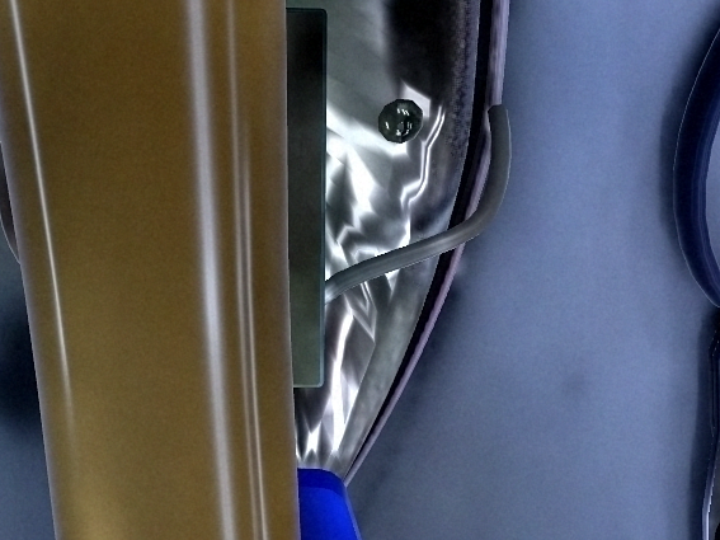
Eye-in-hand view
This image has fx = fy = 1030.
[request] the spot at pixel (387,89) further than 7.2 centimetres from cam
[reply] Yes
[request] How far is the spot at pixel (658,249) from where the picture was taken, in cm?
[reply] 24.1 centimetres
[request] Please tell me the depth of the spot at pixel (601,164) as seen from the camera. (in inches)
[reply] 9.1 inches
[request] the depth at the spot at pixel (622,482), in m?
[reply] 0.267 metres
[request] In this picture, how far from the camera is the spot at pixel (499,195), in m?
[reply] 0.197 metres
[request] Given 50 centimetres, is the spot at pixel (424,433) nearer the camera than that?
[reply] Yes
